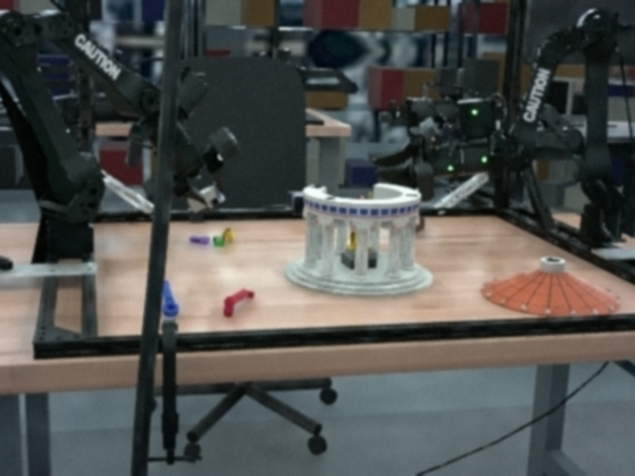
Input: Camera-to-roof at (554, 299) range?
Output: Around 1.32m
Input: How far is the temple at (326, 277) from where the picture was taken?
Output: Around 1.39m
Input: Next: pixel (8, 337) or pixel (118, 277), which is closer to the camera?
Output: Pixel (8, 337)
